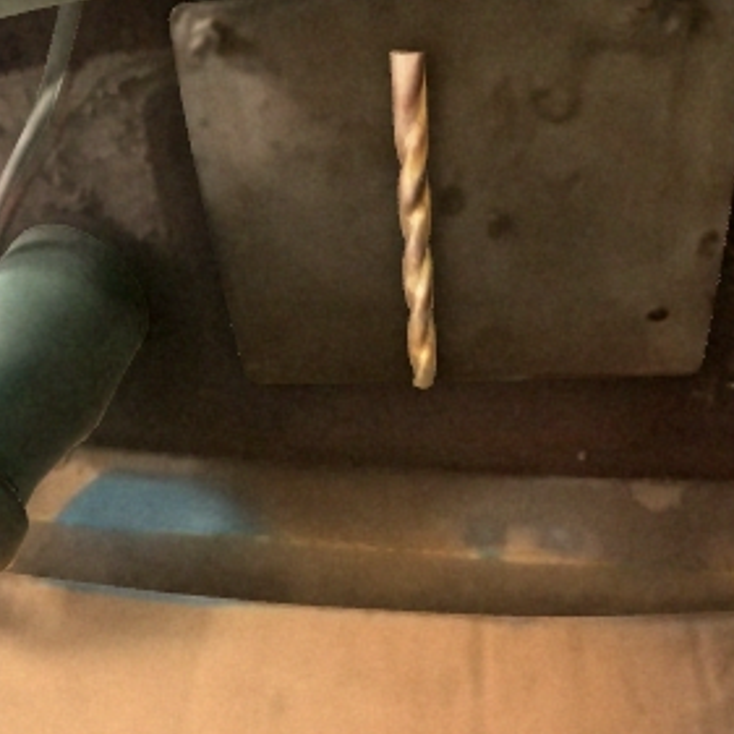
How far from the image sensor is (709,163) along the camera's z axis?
21.2 centimetres

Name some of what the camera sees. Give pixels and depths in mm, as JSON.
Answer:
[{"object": "flat metal plate", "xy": [578, 270], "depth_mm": 244}, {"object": "green oil can", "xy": [50, 301], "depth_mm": 239}]

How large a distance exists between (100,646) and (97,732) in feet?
0.095

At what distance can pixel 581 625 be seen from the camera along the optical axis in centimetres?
21.7

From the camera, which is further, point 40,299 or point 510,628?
point 40,299

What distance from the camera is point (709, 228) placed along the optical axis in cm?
22.6

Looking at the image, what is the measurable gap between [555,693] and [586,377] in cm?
12.4

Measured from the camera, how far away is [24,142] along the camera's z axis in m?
0.212

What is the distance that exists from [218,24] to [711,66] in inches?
6.06

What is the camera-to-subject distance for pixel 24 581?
232 mm

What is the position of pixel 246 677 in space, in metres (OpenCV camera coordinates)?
(-0.039, 0.095, 0.209)

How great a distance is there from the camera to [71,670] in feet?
0.702

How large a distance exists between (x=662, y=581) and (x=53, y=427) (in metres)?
0.237

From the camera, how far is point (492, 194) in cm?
23.1

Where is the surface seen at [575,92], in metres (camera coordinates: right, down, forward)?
(0.062, -0.085, 0.205)

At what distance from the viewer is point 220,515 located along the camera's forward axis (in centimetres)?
30.5
